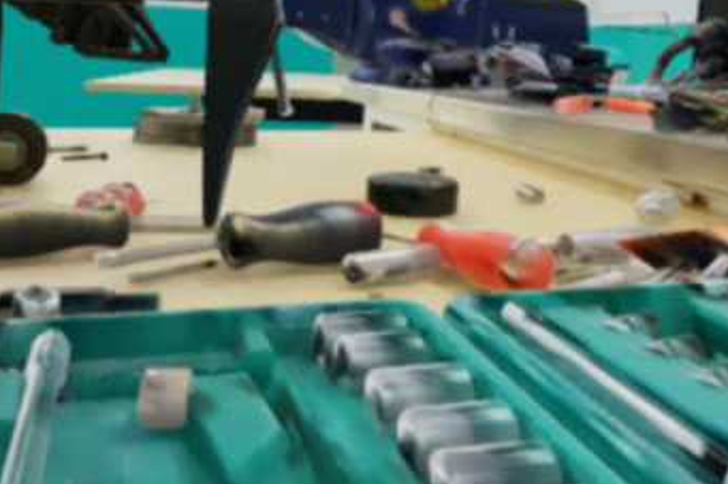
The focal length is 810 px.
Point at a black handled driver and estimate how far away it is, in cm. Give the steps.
Location: (310, 224)
Edges: (236, 211), (239, 270)
Span in pixels = √((239 - 236)² + (270 - 211)²) = 59 px
Physical span ≈ 2.6 cm
Distance from the camera = focal length × physical span / span in pixels = 810 × 2.6 / 59 = 35.7 cm
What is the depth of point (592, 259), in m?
0.41
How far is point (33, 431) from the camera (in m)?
0.17
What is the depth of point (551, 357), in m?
0.24
